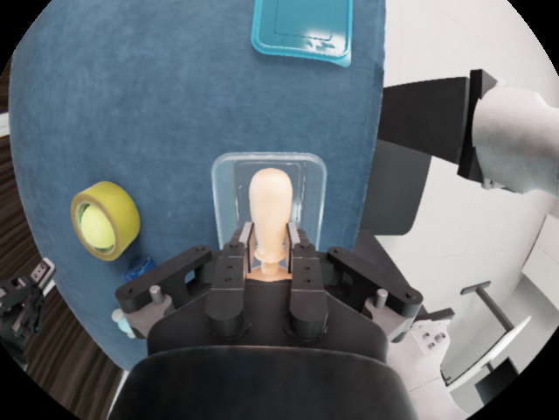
est. distance the bright yellow ball at (96, 224) to pixel (304, 278) (centimetres)	26.7
the yellow tape roll at (106, 191) → pixel (417, 117) length (centimetres)	52.5
camera-to-yellow tape roll at (106, 191) distance (centimetres)	21.3
pixel (472, 79) camera depth (centimetres)	17.9
farthest of the bright yellow ball at (96, 224) and pixel (417, 117)	pixel (417, 117)
depth reading for pixel (242, 261) (centimetres)	9.2
pixel (321, 256) camera depth (centimetres)	11.6
Distance (pixel (50, 226), pixel (472, 79)) (centimetres)	80.0
